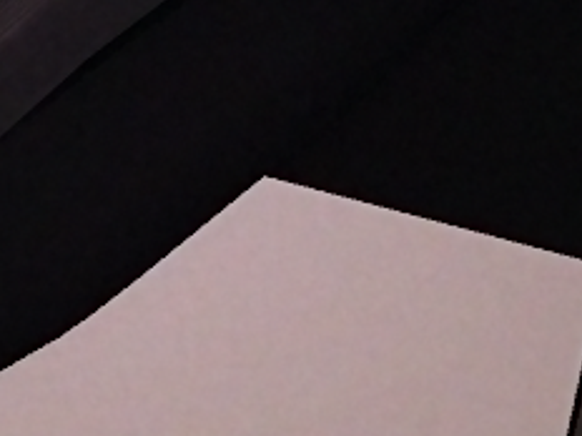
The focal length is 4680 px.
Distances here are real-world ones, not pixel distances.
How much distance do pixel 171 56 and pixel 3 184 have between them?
0.357 ft

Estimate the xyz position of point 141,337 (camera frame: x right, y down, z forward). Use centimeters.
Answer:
(-7.5, 6.0, 236.5)

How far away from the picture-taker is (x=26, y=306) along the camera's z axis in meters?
2.367

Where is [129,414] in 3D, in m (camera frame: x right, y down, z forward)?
(-0.081, 0.099, 2.347)

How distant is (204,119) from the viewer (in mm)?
2386

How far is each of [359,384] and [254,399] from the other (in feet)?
0.175

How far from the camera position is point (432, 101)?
239.8 centimetres

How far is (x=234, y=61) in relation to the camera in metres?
2.397

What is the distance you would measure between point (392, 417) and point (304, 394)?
4.7 cm

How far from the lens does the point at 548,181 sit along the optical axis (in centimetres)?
236.4

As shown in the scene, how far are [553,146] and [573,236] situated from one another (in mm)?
53

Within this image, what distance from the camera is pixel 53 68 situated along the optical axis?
2.402 m

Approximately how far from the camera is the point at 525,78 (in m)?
2.393

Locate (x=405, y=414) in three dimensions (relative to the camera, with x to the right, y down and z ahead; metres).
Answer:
(0.056, 0.097, 2.317)

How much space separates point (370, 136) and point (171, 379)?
165mm

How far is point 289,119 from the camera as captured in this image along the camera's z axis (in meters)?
2.391

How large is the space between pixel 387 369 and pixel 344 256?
6.8 cm

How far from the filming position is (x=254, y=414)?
91.87 inches
